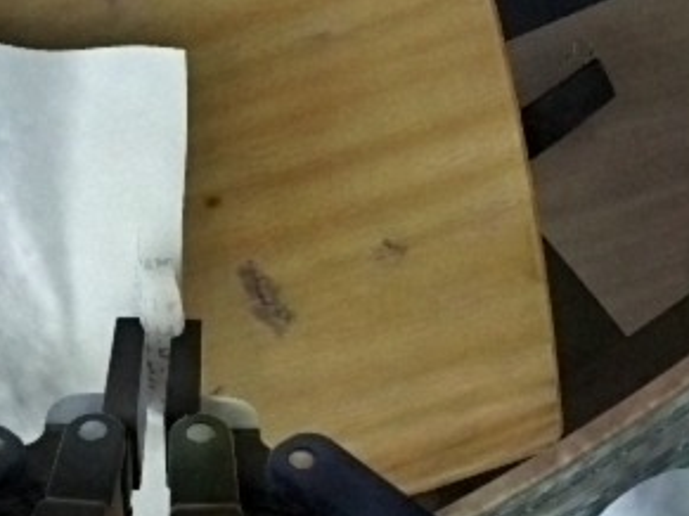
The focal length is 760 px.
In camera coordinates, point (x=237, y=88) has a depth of 193 mm.
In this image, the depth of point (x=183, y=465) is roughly 129 mm.
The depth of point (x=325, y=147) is 204 mm.
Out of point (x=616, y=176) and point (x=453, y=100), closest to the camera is point (x=453, y=100).
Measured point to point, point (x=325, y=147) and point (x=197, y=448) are 98 mm apart.
